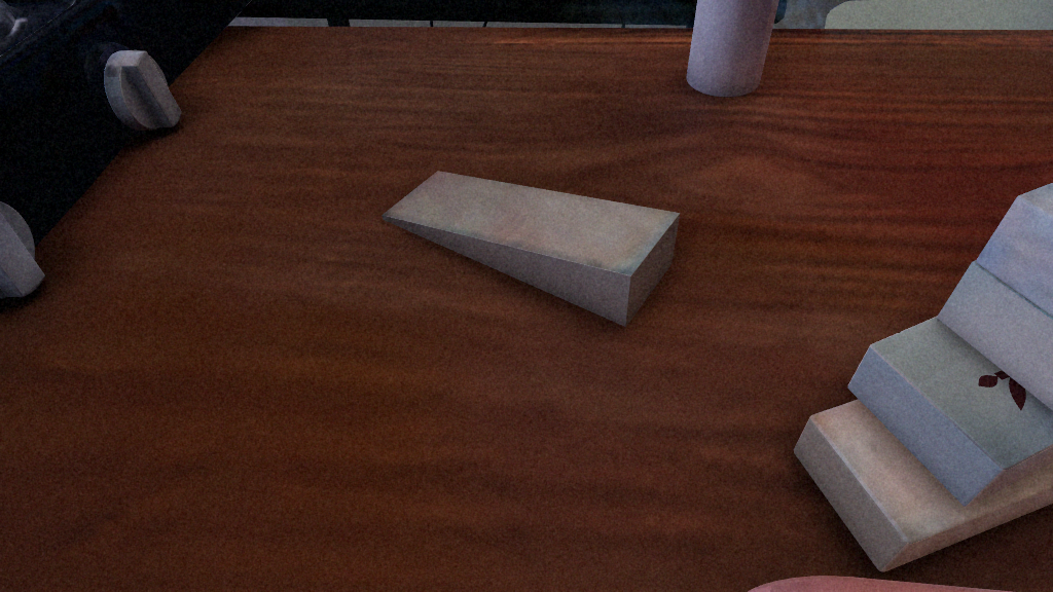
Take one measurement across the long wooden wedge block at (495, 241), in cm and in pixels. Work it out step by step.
Actual span ≈ 8.9 cm
Opposite edges: (392, 223), (666, 272)
Span in the image = √((666 - 392)² + (272 - 223)²) = 278 px
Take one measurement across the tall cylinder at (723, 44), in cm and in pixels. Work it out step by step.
Actual span ≈ 2.9 cm
Opposite edges: (692, 40), (766, 51)
Span in the image = √((766 - 692)² + (51 - 40)²) = 75 px
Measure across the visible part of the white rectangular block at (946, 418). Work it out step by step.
Actual span ≈ 2.3 cm
Opposite edges: (911, 453), (998, 367)
Span in the image = √((998 - 911)² + (453 - 367)²) = 122 px
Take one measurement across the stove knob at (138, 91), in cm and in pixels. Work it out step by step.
Actual span ≈ 2.3 cm
Opposite edges: (110, 105), (165, 79)
Span in the image = √((165 - 110)² + (105 - 79)²) = 61 px
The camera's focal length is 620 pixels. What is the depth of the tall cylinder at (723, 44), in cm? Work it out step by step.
Depth = focal length · actual span / span in the image = 620 · 2.9 / 75 = 24.0 cm
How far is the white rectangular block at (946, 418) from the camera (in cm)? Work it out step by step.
Depth = focal length · actual span / span in the image = 620 · 2.3 / 122 = 11.7 cm
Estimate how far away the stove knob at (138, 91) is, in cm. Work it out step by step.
Depth = focal length · actual span / span in the image = 620 · 2.3 / 61 = 23.4 cm
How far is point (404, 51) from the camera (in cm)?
29.5
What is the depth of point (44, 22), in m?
0.236
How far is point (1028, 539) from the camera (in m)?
0.126
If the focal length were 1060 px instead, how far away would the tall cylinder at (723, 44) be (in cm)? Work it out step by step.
Depth = focal length · actual span / span in the image = 1060 · 2.9 / 75 = 41.0 cm
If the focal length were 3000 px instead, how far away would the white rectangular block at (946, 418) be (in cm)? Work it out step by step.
Depth = focal length · actual span / span in the image = 3000 · 2.3 / 122 = 56.6 cm
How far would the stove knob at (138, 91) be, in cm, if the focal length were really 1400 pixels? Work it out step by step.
Depth = focal length · actual span / span in the image = 1400 · 2.3 / 61 = 52.8 cm
